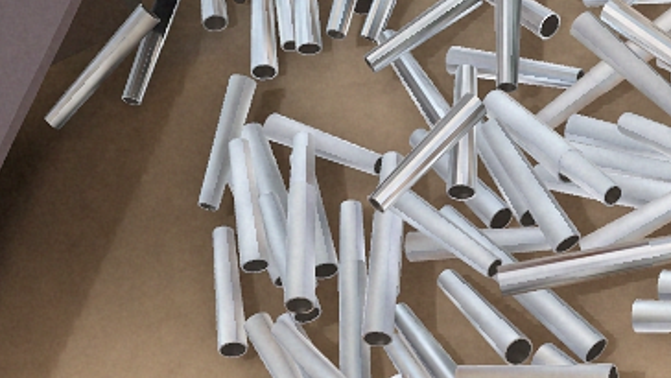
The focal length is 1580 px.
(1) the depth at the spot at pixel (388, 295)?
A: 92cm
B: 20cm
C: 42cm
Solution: C: 42cm
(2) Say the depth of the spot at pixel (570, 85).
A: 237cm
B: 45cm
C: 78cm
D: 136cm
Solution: B: 45cm
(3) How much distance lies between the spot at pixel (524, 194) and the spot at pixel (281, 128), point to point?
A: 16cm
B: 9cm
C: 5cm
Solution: B: 9cm
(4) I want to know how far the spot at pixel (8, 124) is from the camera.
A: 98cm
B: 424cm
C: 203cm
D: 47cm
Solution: D: 47cm
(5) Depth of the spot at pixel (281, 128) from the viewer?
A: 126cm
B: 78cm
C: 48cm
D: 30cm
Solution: C: 48cm
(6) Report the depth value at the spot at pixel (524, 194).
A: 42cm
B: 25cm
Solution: A: 42cm
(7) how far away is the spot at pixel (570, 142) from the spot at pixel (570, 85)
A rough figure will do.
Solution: 2cm
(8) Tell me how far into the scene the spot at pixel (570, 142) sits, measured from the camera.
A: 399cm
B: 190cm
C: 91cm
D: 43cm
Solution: D: 43cm
